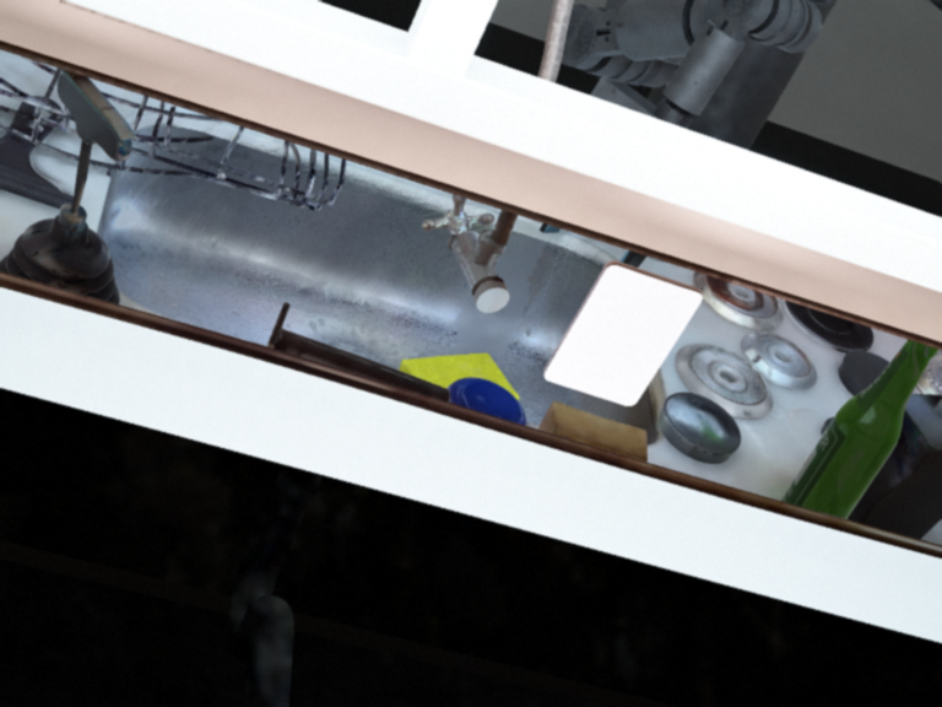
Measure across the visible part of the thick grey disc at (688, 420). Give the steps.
Real span ≈ 8.0 cm
Opposite edges: (663, 404), (734, 451)
Span in pixels = √((734 − 663)² + (451 − 404)²) = 85 px
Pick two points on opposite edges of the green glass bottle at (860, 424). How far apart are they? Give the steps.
Real span ≈ 5.8 cm
Opposite edges: (839, 410), (894, 447)
Span in pixels = √((894 − 839)² + (447 − 410)²) = 66 px
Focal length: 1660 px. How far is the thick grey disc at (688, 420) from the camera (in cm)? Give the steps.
Distance from the camera = focal length × real span / span in pixels = 1660 × 8.0 / 85 = 156.2 cm
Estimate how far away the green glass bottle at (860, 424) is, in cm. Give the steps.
Distance from the camera = focal length × real span / span in pixels = 1660 × 5.8 / 66 = 145.9 cm
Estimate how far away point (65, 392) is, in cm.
132.6
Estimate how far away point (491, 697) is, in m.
2.278
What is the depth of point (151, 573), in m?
2.200
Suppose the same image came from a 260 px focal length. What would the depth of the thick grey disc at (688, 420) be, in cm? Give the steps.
Distance from the camera = focal length × real span / span in pixels = 260 × 8.0 / 85 = 24.5 cm
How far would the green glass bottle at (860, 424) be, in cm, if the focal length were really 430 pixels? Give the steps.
Distance from the camera = focal length × real span / span in pixels = 430 × 5.8 / 66 = 37.8 cm
